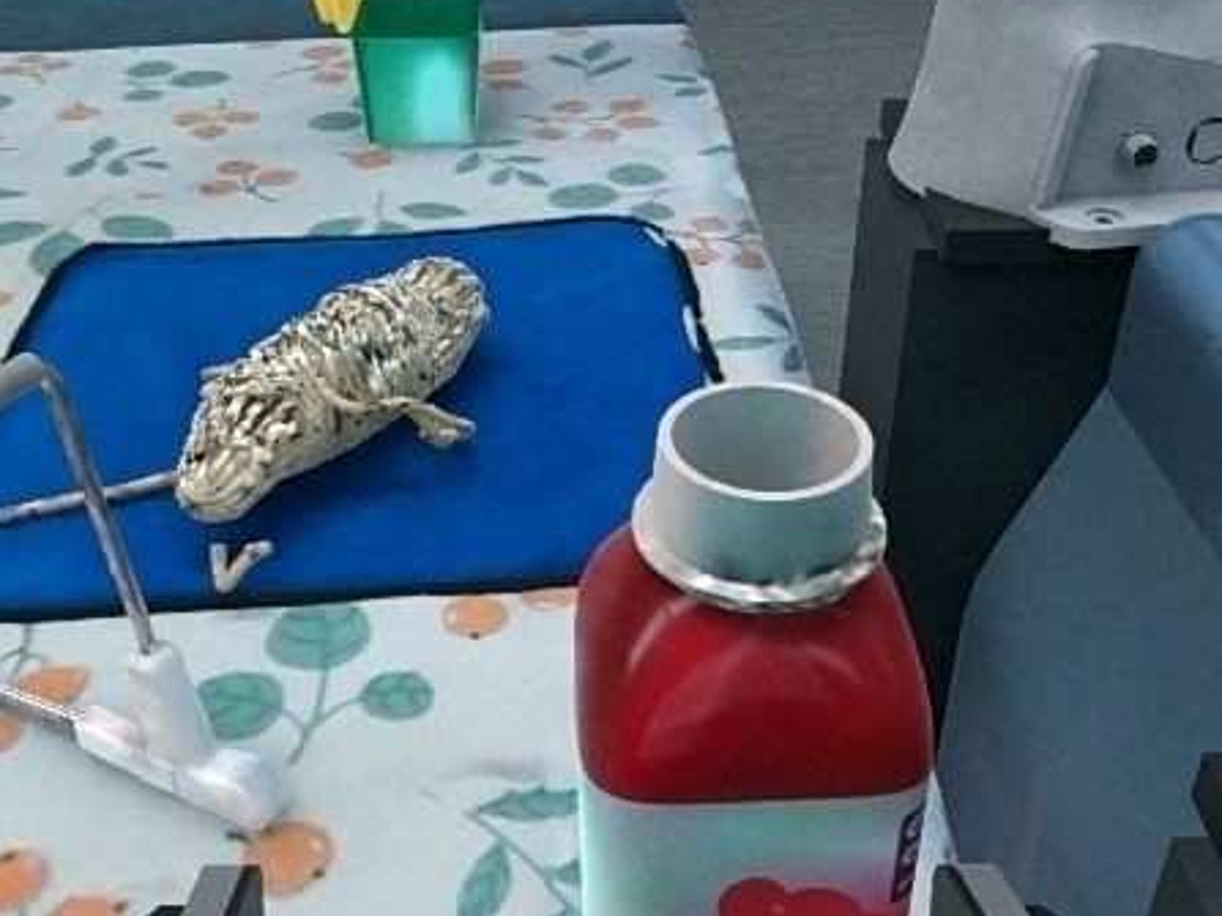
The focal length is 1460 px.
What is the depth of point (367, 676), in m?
0.45
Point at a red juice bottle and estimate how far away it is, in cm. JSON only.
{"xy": [682, 649], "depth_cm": 22.7}
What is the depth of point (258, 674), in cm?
45.5
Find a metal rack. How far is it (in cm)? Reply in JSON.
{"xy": [228, 777], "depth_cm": 39.6}
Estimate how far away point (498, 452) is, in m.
0.55
